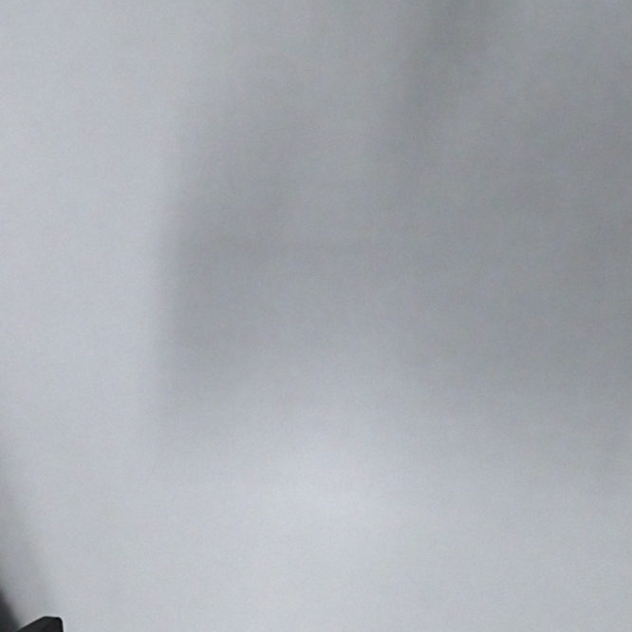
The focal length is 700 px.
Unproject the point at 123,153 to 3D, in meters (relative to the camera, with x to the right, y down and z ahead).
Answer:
(-0.056, -0.048, 0.204)

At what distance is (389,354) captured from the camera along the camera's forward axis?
205 mm

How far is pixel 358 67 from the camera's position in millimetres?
194

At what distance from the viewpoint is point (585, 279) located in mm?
196

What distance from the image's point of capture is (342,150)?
198 mm

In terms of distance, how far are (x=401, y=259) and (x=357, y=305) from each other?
0.018 meters

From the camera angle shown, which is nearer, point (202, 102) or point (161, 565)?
point (202, 102)

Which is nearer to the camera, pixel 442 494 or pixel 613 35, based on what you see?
pixel 613 35

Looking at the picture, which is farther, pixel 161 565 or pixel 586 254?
pixel 161 565

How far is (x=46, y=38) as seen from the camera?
0.662 feet

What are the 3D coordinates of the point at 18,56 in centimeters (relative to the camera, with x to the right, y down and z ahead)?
(-8.7, -7.6, 20.3)

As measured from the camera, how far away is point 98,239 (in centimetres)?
20.9

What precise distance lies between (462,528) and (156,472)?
9.5cm

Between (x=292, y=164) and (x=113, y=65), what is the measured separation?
5.9 centimetres

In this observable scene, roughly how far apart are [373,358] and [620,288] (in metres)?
0.072

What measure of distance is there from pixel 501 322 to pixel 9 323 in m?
0.149

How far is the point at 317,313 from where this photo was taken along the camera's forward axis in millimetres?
205

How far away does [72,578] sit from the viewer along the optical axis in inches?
8.87

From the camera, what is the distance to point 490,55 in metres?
0.191

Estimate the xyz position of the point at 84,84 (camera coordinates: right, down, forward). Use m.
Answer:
(-0.067, -0.067, 0.203)
